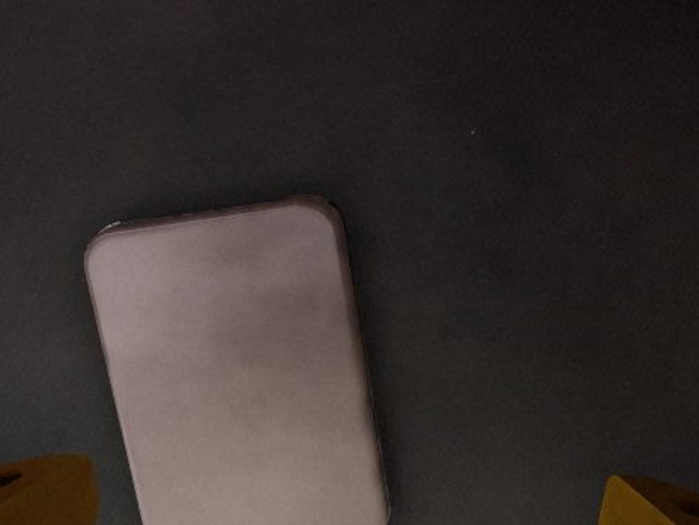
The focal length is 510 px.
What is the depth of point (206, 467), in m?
0.122
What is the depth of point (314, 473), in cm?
12.2
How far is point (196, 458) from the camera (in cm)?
12.2
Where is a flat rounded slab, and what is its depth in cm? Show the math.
Position in the image: (284, 464)
Endpoints: (116, 405), (369, 366)
Size in the image = √((369 − 116)² + (405 − 366)²) = 256 px
Physical size ≈ 6.0 cm
Depth = focal length × physical size / size in the image = 510 × 6.0 / 256 = 12.0 cm
